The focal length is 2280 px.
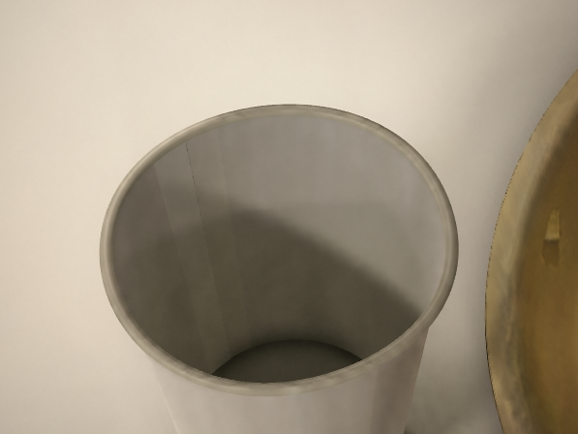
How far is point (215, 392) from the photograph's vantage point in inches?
19.33

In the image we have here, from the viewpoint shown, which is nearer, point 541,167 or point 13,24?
point 541,167

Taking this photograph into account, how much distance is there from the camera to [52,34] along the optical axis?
2.153 ft

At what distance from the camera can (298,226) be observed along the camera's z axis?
0.55 metres

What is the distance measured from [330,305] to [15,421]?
8.6 centimetres

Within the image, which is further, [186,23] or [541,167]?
[186,23]

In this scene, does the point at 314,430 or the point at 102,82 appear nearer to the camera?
the point at 314,430

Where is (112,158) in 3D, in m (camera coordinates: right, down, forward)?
(-0.049, -0.016, 0.629)

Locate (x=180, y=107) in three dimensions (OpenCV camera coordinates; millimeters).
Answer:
(-30, -31, 639)

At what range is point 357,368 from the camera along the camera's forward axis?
48.1cm

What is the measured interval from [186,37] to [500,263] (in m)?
0.13

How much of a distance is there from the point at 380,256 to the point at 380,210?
16 millimetres

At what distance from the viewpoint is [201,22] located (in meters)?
0.66

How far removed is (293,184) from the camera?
21.29 inches

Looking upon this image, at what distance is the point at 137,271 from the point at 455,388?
101 millimetres

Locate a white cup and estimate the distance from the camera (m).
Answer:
(311, 271), 0.564 m

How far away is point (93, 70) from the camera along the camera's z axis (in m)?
0.65

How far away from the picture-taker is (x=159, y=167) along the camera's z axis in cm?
51.9
